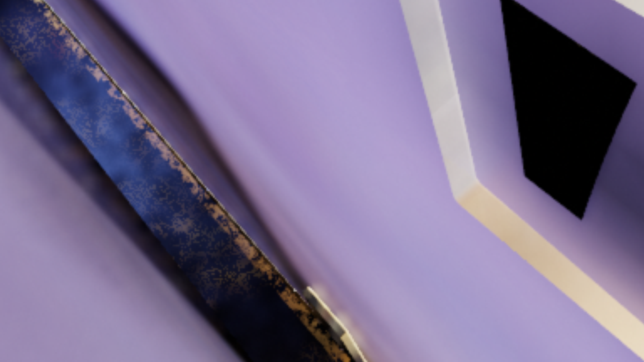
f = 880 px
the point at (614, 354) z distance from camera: 0.8 ft.
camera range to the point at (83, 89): 6.0 ft.
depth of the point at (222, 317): 4.9 ft.
